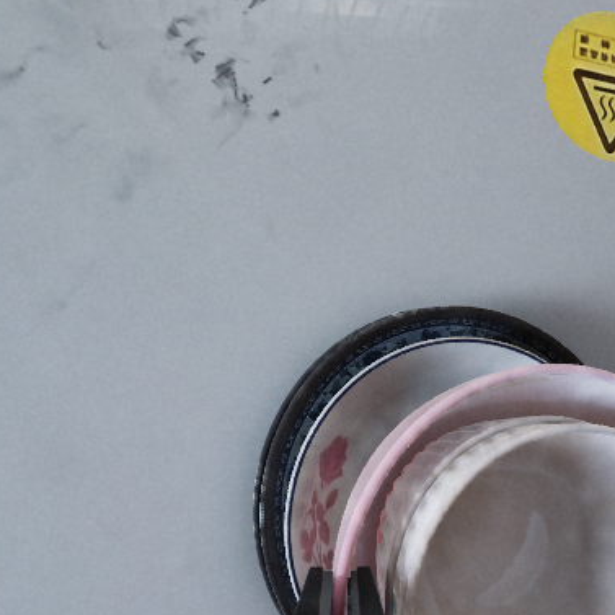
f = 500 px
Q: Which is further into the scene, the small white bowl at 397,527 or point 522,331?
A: Of the small white bowl at 397,527 and point 522,331, the camera is farther from point 522,331.
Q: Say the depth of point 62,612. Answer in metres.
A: Point 62,612 lies at roughly 0.245 meters from the camera.
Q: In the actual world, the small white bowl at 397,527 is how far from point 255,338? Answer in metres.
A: The Euclidean distance from the small white bowl at 397,527 to point 255,338 measures 0.134 meters.
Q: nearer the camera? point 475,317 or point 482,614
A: In the comparison between point 475,317 and point 482,614, the closer to the camera is point 482,614.
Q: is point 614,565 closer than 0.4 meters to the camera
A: yes
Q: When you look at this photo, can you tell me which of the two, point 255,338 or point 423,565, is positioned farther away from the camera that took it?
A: Of point 255,338 and point 423,565, the more distant from the viewpoint is point 255,338.
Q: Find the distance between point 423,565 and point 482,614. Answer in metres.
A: The real-world distance between point 423,565 and point 482,614 is approximately 0.034 meters.
